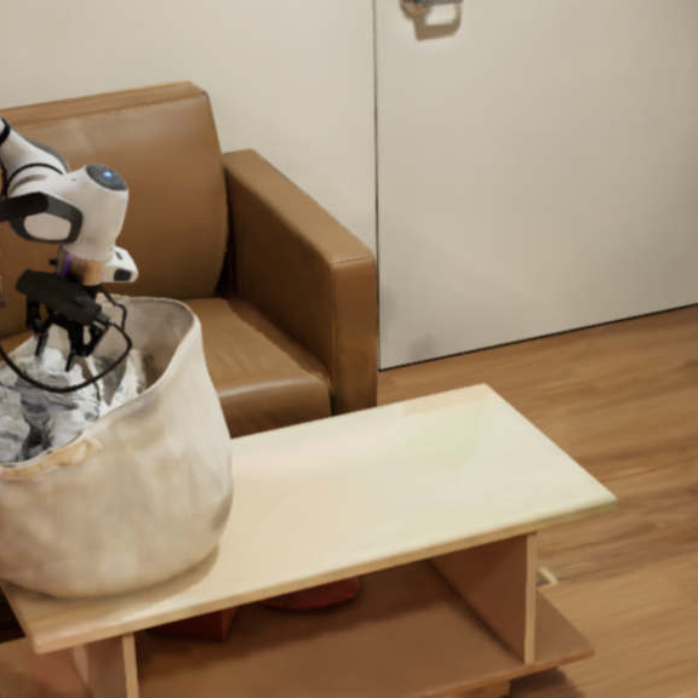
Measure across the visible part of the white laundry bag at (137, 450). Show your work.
Actual size ≈ 46.1 cm
Opposite edges: (21, 586), (207, 368)
Size in pixels = √((207 − 21)² + (586 − 368)²) = 287 px
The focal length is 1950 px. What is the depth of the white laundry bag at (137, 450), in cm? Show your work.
Distance = focal length × actual size / size in pixels = 1950 × 46.1 / 287 = 313.2 cm
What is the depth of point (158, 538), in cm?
311.9
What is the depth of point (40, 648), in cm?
307.6
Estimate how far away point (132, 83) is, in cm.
432.8
